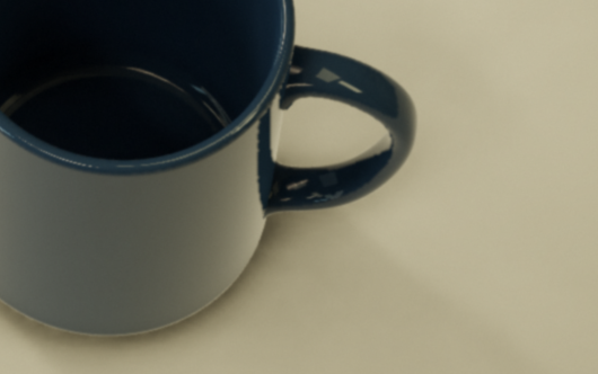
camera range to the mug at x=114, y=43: 1.151 metres.
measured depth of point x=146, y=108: 1.151 metres.
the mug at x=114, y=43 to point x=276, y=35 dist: 0.089 metres.
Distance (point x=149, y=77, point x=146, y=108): 0.009 metres.
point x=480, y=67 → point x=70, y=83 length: 0.103 metres.
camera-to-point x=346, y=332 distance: 1.136 metres.
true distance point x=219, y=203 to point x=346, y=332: 0.073 metres.
